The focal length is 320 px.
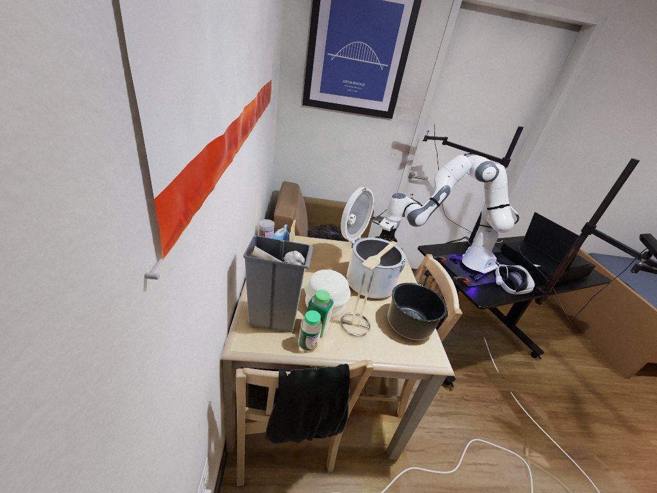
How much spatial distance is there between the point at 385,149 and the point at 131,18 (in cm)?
220.9

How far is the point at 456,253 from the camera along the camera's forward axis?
209.1cm

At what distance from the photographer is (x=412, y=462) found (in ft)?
5.517

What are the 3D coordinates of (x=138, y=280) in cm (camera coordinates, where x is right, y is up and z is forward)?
(-28.2, -5.0, 46.7)

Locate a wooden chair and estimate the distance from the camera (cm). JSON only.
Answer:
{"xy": [443, 285], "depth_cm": 162.2}

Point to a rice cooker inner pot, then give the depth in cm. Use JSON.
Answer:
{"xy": [419, 307], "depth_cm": 149.5}

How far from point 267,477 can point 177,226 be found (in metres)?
1.491

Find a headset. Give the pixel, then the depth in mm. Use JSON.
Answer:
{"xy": [525, 281], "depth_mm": 1806}

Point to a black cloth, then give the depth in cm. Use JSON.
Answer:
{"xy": [310, 396], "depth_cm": 102.4}

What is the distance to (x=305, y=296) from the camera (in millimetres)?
1487

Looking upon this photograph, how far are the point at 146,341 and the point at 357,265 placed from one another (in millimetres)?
1051

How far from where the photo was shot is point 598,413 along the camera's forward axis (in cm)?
211.3

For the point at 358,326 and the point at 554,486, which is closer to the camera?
the point at 358,326

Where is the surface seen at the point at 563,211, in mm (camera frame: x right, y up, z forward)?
(2036, 303, 2733)

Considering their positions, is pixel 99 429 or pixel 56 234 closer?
pixel 56 234

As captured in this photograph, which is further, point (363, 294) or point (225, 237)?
point (363, 294)

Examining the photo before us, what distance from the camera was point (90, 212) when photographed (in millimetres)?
341

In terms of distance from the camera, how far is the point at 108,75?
13.66 inches

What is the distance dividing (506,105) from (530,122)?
0.254 meters

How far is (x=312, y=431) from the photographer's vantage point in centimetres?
114.9

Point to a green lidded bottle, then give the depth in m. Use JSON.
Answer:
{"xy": [312, 334], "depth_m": 1.167}

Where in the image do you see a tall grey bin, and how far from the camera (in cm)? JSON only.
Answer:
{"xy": [276, 309], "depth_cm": 122.1}

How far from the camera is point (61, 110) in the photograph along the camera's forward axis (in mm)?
287
